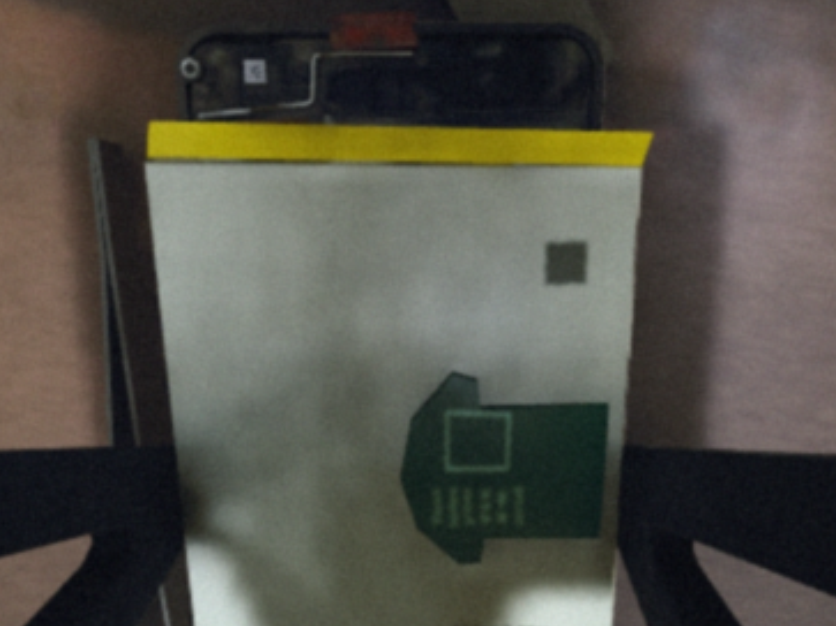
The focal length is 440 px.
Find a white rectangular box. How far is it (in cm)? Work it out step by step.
Pixel: (418, 516)
Edge pixels: (172, 432), (623, 443)
Apparent size = sqrt((623 - 172)^2 + (443 - 432)^2) = 451 px
Real size: about 7.0 cm
Distance from the camera = focal length * real size / apparent size = 440 * 7.0 / 451 = 6.8 cm
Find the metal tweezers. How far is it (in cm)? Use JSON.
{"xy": [139, 415], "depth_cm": 8.9}
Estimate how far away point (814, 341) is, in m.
0.094
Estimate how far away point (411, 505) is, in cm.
6.8
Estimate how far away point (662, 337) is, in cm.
9.4
